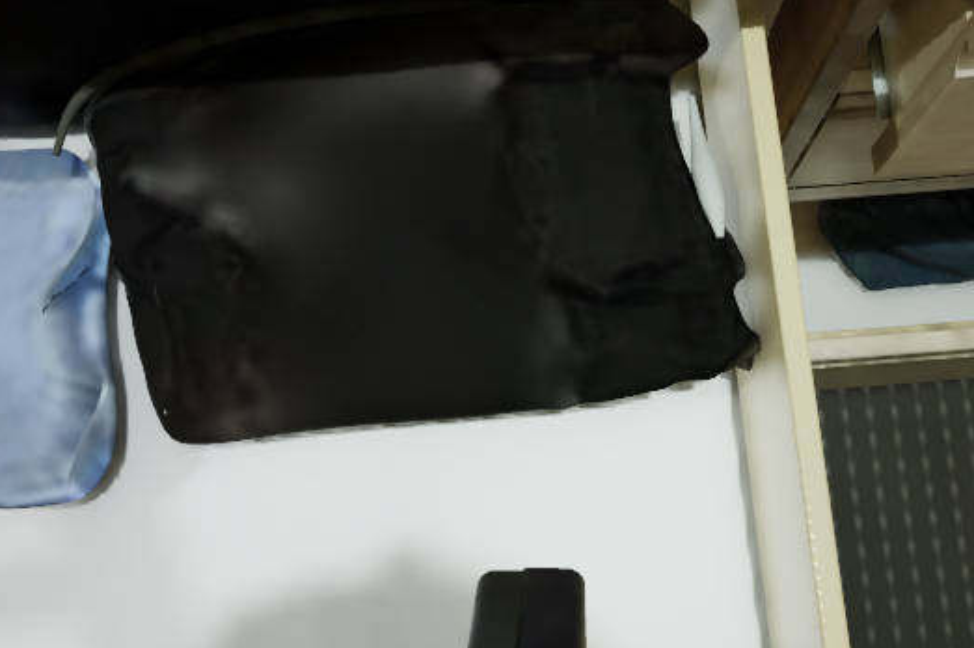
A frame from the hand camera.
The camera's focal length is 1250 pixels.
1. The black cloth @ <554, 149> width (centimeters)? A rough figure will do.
23
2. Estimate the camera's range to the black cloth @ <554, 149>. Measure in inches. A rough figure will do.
26
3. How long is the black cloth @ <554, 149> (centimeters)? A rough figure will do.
32
